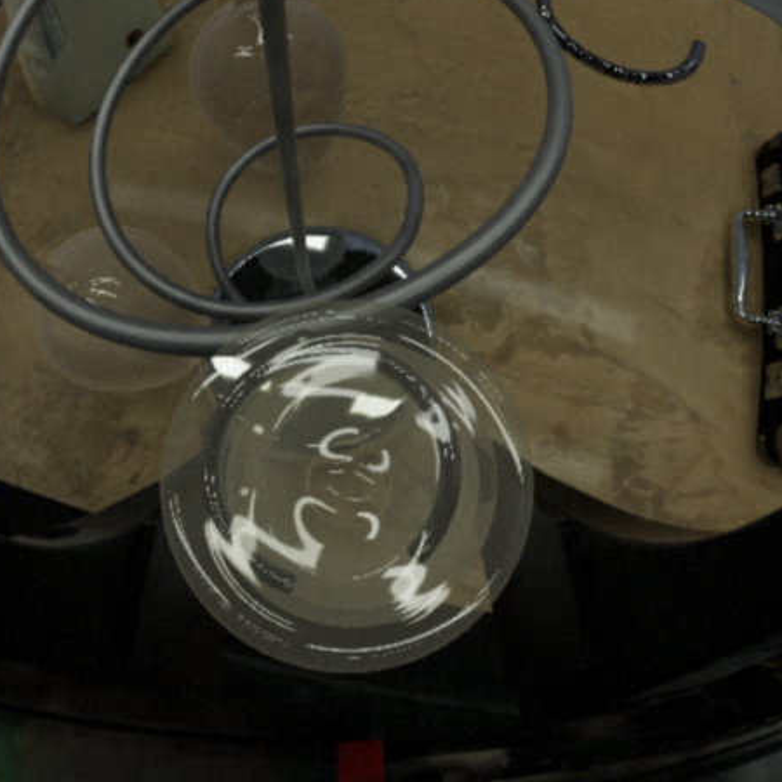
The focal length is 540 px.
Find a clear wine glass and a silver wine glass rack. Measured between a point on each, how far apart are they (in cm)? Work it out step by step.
Clear wine glass: at (386, 499), depth ≈ 8.0 cm
Silver wine glass rack: at (346, 252), depth ≈ 31.5 cm
Offset in the image plane ≈ 12.1 cm
Depth offset = 31.5 − 8.0 = 23.5 cm
Total distance = √(offset in the image plane² + depth offset²) = √(12.1² + 23.5²) = 26.4 cm
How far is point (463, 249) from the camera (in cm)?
9.5
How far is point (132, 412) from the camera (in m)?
0.32
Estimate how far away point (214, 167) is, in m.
0.34
